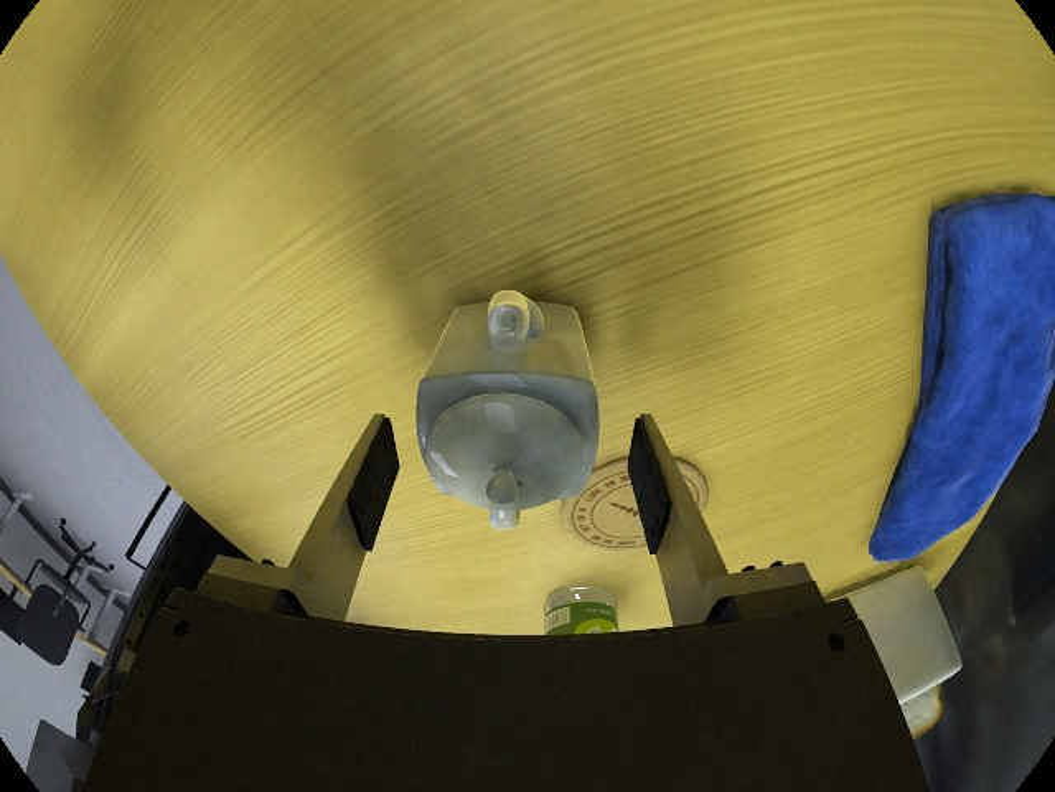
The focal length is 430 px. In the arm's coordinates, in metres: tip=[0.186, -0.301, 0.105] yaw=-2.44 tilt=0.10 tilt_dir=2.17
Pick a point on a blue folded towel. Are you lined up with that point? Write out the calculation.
Blue folded towel: at (991, 383)
Spot straight below the gripper: (516, 362)
Error right in the picture ≈ 0.326 m
Error up in the picture ≈ 0.010 m (measured in the arm's xy plane; from this camera angle, the point appears below the landing spot)
Picture right, in the arm's axes = (cos(yaw), sin(yaw)) = (cos(-2.44), sin(-2.44)) = (-0.764, -0.645)
Picture up, in the arm's axes = (-sin(yaw), cos(yaw)) = (0.645, -0.764)
Move = error right × picture right + error up × picture up = 0.326 × (-0.764, -0.645) + 0.010 × (0.645, -0.764) = (-0.243, -0.218) m
Target = tip + move = (0.186, -0.301) + (-0.243, -0.218) = (-0.057, -0.519) m
Distance to move = √((-0.243)² + (-0.218)²) = 0.326 m
Lined up (within 0.02 m)? 0.326 ≥ 0.02, so no
